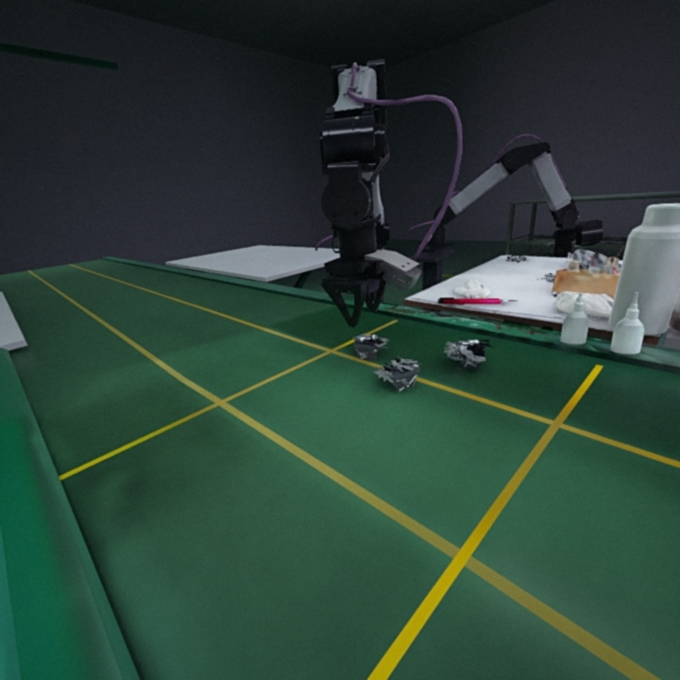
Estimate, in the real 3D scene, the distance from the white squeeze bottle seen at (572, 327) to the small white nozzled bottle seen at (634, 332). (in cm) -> 7.3 centimetres
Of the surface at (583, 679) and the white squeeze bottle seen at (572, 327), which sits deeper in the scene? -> the white squeeze bottle seen at (572, 327)
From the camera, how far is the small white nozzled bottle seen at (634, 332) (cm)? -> 47.6 centimetres
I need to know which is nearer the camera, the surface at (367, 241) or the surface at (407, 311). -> the surface at (367, 241)
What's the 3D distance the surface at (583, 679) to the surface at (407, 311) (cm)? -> 61.8 centimetres
